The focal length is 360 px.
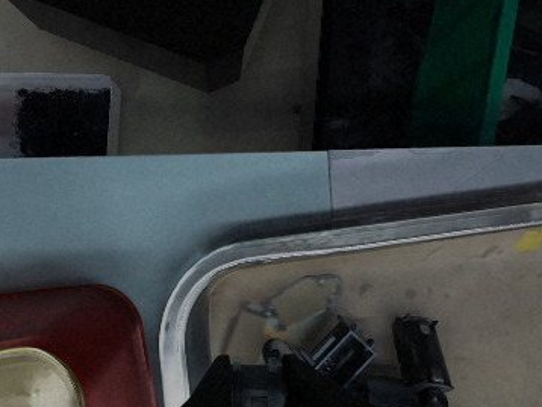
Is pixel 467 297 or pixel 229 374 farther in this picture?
pixel 467 297

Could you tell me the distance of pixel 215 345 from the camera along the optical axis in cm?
17.8

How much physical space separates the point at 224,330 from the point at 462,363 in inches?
4.31

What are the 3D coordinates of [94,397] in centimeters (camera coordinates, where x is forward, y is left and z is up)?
(11.7, 5.8, -6.0)

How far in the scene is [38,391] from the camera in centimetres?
11.2

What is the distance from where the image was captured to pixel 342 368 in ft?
0.569

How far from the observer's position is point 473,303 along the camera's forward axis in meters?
0.195

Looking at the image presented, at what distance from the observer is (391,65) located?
0.716 m

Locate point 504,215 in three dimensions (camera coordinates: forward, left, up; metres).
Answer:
(0.175, -0.096, -0.002)

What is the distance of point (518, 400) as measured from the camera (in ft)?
0.650

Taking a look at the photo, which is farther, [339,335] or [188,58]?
[188,58]

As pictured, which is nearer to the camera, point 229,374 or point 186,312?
point 229,374

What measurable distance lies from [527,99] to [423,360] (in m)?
0.684

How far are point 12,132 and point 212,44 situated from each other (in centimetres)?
60.9

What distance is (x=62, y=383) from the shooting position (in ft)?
0.371

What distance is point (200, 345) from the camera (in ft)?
0.566
